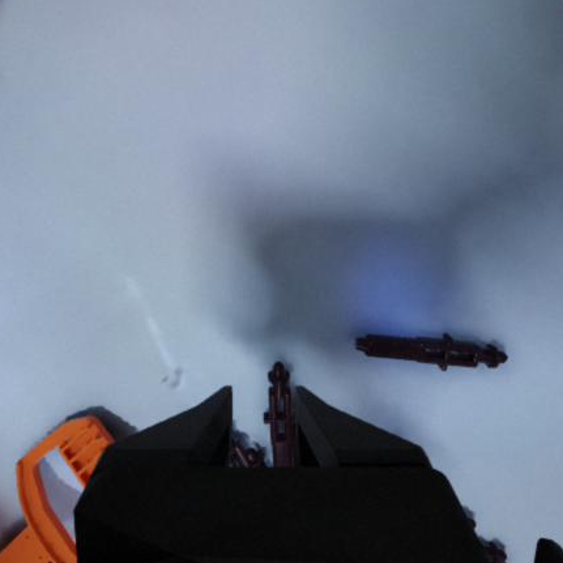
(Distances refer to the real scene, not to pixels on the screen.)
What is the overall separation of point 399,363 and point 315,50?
0.136 meters

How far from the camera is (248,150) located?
17.9 centimetres

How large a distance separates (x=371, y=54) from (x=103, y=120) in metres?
0.105

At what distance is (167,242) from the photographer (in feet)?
0.622

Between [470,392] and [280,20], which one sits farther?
[470,392]

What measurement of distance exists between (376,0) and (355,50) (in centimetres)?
1.8

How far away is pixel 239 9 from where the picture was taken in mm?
162

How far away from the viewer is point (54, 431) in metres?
0.211

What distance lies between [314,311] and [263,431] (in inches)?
2.47

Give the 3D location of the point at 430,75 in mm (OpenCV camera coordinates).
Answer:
(56, -79, 173)

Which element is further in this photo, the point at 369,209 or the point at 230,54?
the point at 369,209

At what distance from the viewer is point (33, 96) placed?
0.168m

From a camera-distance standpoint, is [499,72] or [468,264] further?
[468,264]

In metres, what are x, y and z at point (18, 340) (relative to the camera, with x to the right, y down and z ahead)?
(-0.114, 0.025, 0.201)

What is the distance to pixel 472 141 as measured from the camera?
182mm

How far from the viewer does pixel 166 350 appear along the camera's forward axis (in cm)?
20.6

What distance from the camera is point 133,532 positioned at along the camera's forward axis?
8.4 cm
